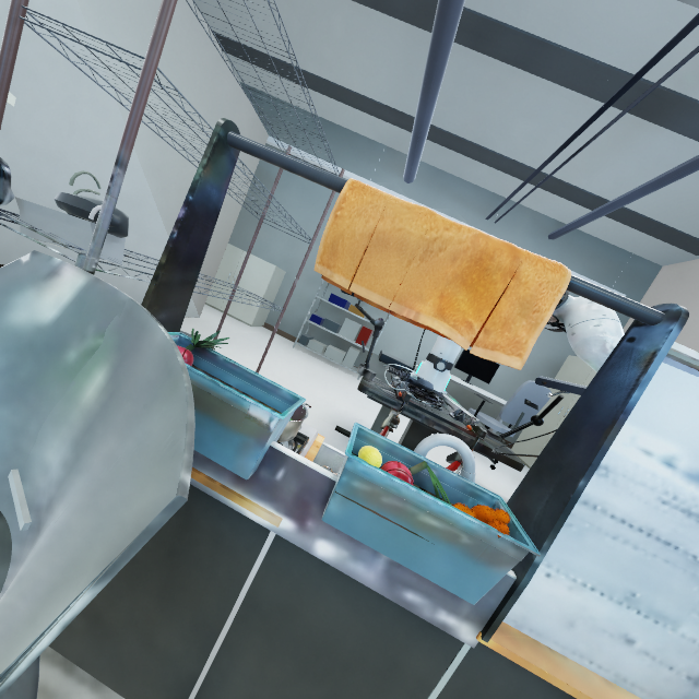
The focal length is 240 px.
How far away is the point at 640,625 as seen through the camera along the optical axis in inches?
13.67

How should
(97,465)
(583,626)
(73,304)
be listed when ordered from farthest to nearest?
(583,626) > (73,304) > (97,465)

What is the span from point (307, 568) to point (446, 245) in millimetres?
538

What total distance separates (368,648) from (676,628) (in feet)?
1.458

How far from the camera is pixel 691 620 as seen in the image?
33.8 cm

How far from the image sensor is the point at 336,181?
0.351 metres

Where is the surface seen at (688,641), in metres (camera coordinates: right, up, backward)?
(0.482, -0.416, -0.341)

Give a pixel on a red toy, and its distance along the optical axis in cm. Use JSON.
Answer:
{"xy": [187, 359], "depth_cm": 38.2}

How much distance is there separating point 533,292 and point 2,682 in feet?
1.527

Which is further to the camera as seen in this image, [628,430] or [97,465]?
[628,430]

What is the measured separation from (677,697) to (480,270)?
0.687 meters

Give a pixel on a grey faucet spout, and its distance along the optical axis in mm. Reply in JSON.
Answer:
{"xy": [424, 445], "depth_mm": 402}

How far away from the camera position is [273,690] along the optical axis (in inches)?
16.24

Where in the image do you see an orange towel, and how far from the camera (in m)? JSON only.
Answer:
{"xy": [481, 285], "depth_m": 0.330}

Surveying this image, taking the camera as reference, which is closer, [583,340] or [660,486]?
[660,486]

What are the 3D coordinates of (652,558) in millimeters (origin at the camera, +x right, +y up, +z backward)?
(426, -294, -337)

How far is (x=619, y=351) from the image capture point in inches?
13.56

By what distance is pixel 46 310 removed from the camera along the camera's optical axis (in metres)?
0.302

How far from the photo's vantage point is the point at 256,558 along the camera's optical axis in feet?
1.299

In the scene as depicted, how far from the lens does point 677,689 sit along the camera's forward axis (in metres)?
0.349
